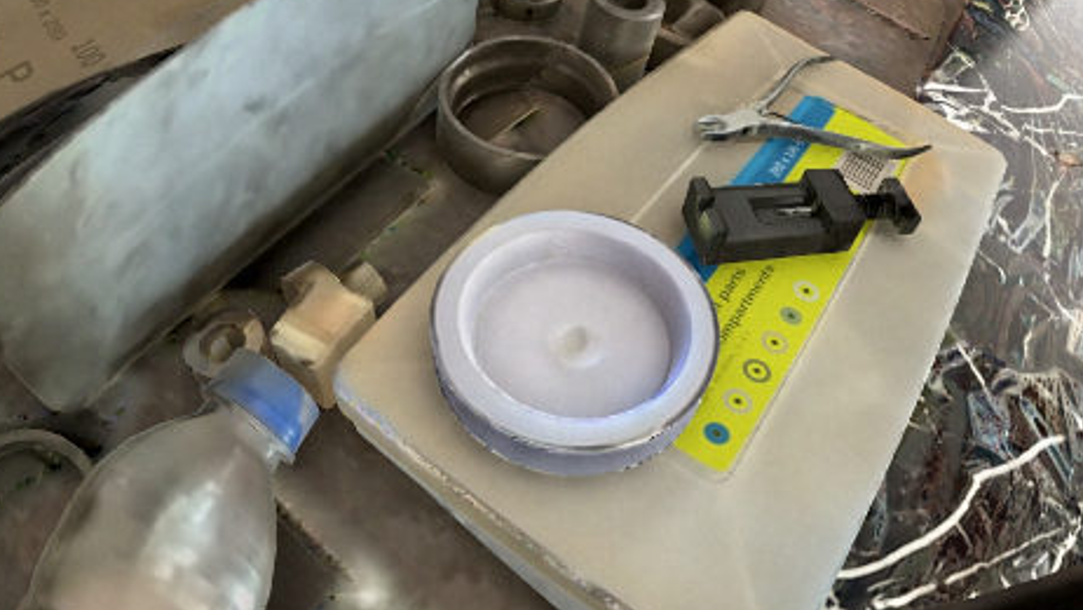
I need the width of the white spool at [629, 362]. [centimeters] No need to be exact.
8
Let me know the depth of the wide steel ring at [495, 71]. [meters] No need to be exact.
0.31
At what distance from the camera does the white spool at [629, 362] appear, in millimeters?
202
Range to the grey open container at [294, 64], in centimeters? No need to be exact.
20
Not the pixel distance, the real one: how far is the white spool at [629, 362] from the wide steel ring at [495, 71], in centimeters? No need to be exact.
17
